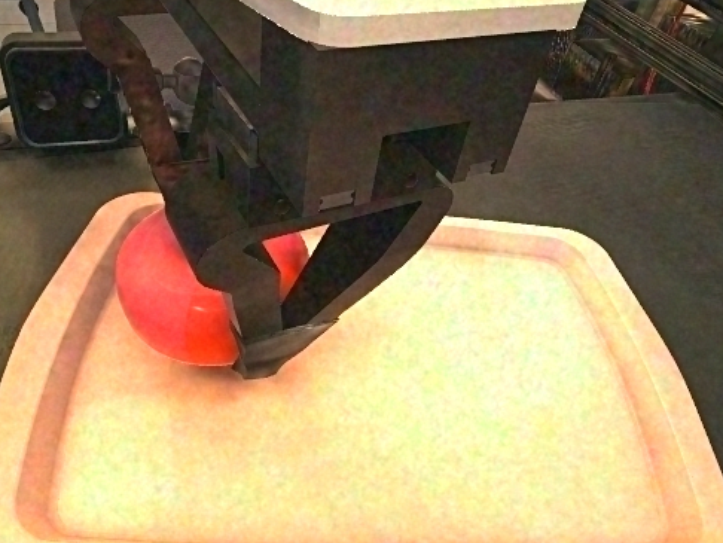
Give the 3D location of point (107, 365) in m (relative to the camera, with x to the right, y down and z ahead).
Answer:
(-0.084, 0.031, 0.190)

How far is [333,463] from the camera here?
178 millimetres

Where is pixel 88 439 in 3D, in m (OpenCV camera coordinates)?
(-0.082, 0.050, 0.172)

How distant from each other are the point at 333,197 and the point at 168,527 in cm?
12.5

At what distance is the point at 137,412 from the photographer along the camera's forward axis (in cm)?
18.0

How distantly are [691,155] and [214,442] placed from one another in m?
0.335

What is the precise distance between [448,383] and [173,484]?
97mm

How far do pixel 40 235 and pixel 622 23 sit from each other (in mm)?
463

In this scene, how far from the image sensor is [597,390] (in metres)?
0.214

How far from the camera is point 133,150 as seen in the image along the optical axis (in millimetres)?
277

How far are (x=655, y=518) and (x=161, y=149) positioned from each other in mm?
194

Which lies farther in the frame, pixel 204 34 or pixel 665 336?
pixel 665 336

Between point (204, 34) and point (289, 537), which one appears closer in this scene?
point (204, 34)

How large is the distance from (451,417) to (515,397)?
0.087 ft

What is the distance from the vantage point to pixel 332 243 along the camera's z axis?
134mm

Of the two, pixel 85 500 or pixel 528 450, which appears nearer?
pixel 85 500

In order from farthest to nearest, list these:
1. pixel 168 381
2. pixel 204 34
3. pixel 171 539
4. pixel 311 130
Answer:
pixel 168 381 > pixel 171 539 > pixel 204 34 > pixel 311 130

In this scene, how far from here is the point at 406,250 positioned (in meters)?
0.124

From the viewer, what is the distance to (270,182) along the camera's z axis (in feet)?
0.294

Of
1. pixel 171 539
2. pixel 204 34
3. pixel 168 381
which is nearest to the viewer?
pixel 204 34

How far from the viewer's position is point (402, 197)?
0.109m

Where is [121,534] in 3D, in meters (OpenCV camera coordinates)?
(-0.065, 0.071, 0.155)

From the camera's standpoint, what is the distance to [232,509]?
0.164 metres
